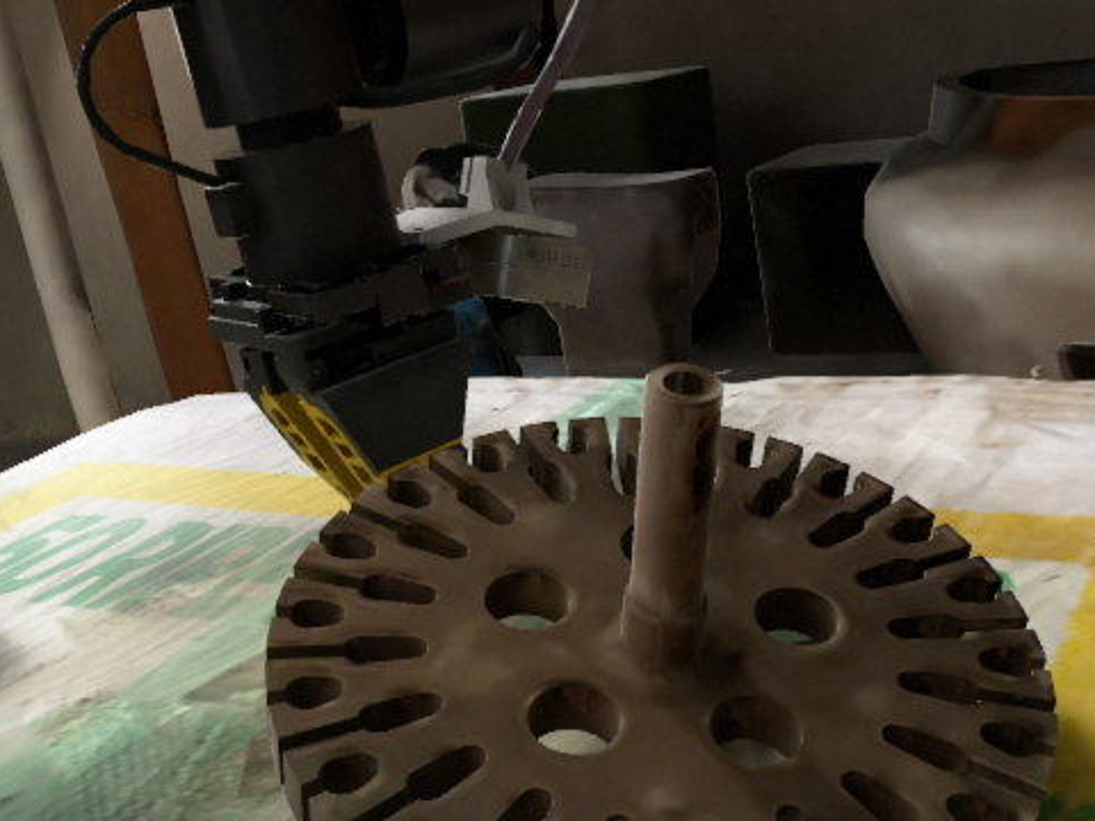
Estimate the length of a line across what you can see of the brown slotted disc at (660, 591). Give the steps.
Real size ≈ 17.2 cm
Opposite edges: (280, 591), (1012, 591)
Apparent size = 1012 − 280 = 732 px
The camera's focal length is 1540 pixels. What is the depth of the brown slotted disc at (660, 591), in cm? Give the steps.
Depth = focal length × real size / apparent size = 1540 × 17.2 / 732 = 36.2 cm
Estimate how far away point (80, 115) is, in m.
1.67
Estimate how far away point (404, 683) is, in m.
0.32
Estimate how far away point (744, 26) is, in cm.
128.8
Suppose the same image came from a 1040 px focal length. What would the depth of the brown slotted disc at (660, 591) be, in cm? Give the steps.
Depth = focal length × real size / apparent size = 1040 × 17.2 / 732 = 24.4 cm
